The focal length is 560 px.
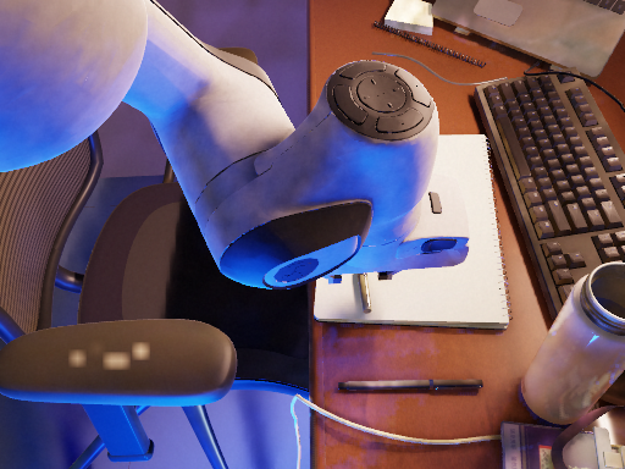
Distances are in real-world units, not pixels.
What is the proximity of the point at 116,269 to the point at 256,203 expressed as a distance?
0.791 meters

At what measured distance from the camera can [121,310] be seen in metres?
1.007

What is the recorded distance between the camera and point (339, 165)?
0.349 metres

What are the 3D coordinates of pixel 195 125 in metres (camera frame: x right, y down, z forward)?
(-0.080, -0.075, 0.389)

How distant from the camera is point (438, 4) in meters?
0.978

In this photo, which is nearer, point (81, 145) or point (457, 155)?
point (457, 155)

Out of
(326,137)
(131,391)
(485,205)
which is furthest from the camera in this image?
(485,205)

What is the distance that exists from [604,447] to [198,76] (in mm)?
492

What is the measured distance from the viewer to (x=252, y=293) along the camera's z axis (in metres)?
1.014

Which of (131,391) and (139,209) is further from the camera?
(139,209)

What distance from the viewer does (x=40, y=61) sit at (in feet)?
0.556

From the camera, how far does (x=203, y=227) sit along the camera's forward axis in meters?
0.385

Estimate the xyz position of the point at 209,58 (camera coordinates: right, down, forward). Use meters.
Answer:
(-0.070, -0.120, 0.382)

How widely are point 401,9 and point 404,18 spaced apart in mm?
32

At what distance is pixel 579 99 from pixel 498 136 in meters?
0.124

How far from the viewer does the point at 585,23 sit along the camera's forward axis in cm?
86.7

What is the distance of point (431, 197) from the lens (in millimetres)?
482
